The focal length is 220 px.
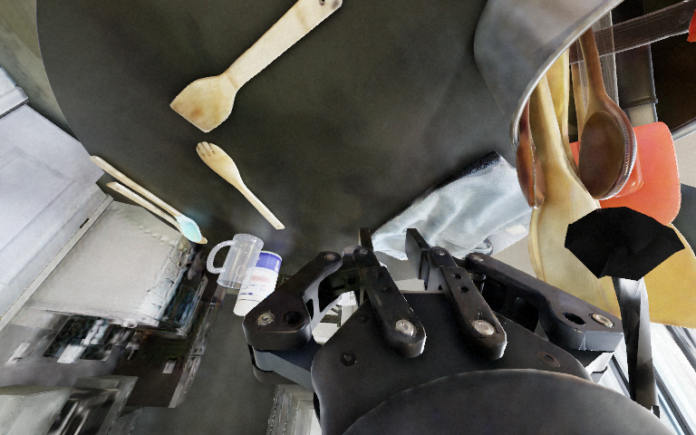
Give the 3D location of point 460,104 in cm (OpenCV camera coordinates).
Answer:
(16.3, -16.3, 31.7)

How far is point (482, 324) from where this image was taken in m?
0.07

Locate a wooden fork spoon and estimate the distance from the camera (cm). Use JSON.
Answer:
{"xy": [217, 161], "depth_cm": 43.3}

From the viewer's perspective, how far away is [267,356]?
0.254ft

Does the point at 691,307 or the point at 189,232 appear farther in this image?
the point at 189,232

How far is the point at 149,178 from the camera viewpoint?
1.664 feet

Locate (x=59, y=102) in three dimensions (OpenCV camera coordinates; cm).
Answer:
(-47.6, -18.9, 36.2)

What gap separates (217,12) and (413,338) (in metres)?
0.37

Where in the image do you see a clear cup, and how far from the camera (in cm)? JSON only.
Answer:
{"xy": [238, 275], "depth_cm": 62.9}

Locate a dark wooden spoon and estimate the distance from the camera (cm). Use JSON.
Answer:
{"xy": [612, 148], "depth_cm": 15.5}

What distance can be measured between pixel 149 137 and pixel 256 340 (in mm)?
510

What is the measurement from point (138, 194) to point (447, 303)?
0.75m

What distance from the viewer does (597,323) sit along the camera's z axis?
7.7 centimetres

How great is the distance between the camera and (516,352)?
0.07m

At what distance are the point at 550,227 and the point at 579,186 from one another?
37mm

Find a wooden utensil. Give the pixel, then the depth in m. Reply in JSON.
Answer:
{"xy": [562, 85], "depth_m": 0.182}

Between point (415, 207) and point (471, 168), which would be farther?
point (415, 207)

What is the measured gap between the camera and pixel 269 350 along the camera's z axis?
77 mm

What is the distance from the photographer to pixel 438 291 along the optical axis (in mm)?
97

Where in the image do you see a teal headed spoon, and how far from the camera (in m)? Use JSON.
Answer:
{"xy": [189, 226], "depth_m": 0.664}

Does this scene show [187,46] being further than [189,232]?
No

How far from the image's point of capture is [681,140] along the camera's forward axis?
0.58 m
